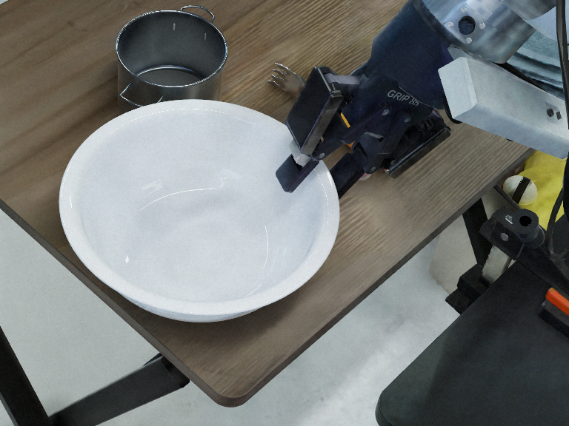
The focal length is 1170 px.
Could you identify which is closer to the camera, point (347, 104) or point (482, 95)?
point (482, 95)

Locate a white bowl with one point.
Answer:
[210,183]

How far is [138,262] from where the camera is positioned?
2.991 feet

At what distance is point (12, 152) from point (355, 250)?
0.30 m

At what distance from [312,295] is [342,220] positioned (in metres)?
0.08

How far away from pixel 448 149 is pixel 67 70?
0.35m

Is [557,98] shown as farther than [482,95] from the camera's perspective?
Yes

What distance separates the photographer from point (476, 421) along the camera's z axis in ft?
2.71

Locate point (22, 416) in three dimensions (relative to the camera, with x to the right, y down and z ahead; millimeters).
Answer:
(-253, 197, 1127)

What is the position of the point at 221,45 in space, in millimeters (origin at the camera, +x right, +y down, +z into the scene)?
(-54, -144, 1002)

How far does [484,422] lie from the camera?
82.6 cm

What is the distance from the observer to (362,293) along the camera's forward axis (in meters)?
0.93

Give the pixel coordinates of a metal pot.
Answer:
[173,57]

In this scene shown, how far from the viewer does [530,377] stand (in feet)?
2.80

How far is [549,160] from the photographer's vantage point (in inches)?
68.45

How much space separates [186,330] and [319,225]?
12.9 cm

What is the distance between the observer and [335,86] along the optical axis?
2.677 ft

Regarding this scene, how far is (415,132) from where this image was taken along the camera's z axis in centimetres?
92.3

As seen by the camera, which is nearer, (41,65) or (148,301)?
(148,301)
